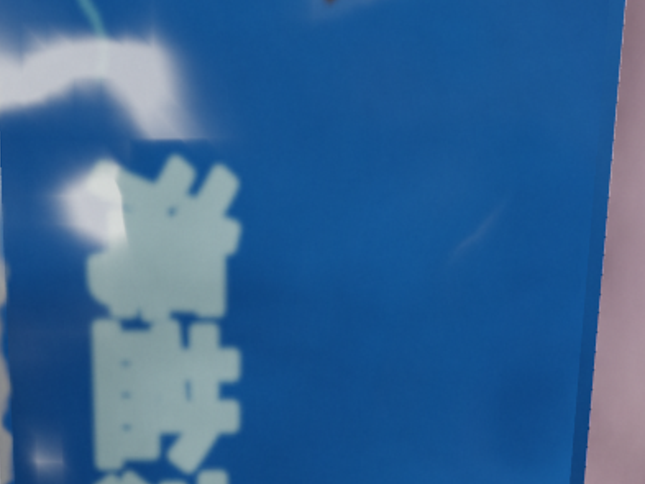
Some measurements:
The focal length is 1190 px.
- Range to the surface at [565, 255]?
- Close to 8.7 cm.
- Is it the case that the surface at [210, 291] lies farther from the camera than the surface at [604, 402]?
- Nope
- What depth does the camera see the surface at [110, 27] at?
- About 7.9 cm from the camera.
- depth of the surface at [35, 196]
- Around 8.3 cm.
